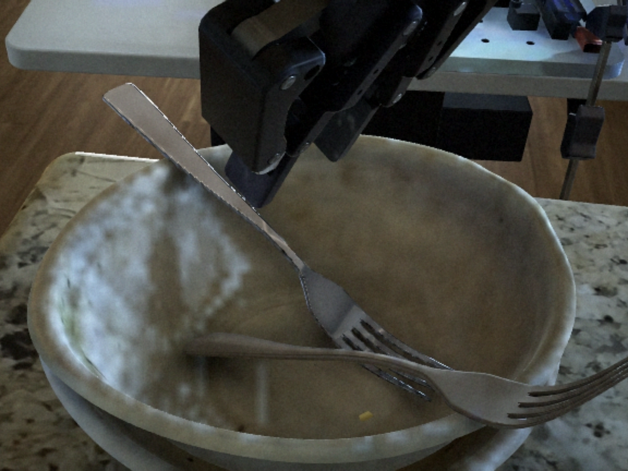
Query: Is the distance from the camera to the spot at pixel (x=504, y=445) greater than the distance to the silver fork at (x=327, y=310)? Answer in JSON.
Result: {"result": false}
Query: Is the distance from the camera to the spot at pixel (x=170, y=45) greater than the distance to the spot at pixel (x=118, y=269)? Answer in JSON.
Result: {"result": true}
Query: Is the distance from the camera to the spot at pixel (x=198, y=156) greater than the distance to the spot at pixel (x=527, y=145)? Answer in JSON.
Result: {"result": false}
Query: How far does the spot at pixel (x=3, y=384) lie from the point of view of this shot? In cm, please. Round it. Answer in JSON.
Result: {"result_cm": 36}
Query: Along the viewing direction, how far away is the spot at pixel (x=231, y=349)? In cm, please. Round it. Answer in JSON.
Result: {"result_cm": 33}
Query: In three-dimensional space, how far apart are the silver fork at (x=327, y=310) and the spot at pixel (x=231, y=349)? In cm, please. Round it. Answer in JSON.
Result: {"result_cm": 5}
